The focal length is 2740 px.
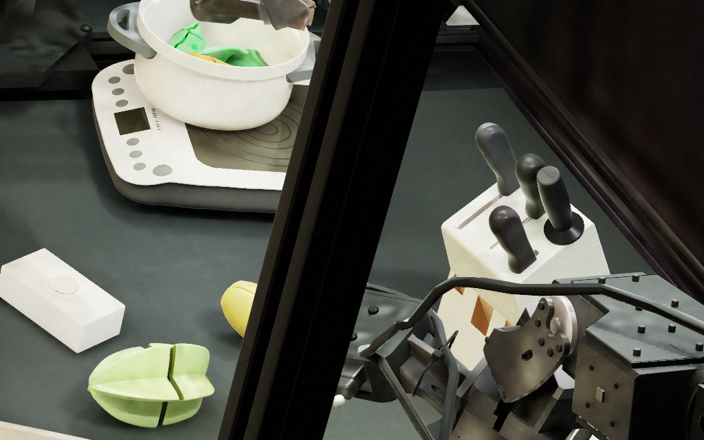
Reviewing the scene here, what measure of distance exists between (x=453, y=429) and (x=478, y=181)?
690mm

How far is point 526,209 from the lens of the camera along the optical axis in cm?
163.7

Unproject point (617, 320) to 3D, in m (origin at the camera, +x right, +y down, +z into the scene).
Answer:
(0.107, 0.041, 1.107)

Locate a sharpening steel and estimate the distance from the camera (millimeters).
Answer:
(568, 232), 1620 millimeters

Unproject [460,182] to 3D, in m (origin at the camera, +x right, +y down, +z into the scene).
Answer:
(0.075, -0.026, 1.906)

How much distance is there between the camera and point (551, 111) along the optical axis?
1.983 meters

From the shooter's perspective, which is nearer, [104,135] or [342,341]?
[342,341]

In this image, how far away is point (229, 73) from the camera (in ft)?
5.844

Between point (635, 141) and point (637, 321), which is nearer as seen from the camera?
point (637, 321)

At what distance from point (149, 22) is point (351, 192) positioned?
3.913 ft

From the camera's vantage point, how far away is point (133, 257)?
1737 mm

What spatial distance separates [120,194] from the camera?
5.887ft

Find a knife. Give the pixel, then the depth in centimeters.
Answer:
[505,223], 157.5 centimeters

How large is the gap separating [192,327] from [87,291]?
0.241 feet

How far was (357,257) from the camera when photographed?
0.678 m

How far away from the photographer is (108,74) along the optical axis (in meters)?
1.864

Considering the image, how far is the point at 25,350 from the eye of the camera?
5.342ft

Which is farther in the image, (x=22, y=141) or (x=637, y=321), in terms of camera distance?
(x=22, y=141)
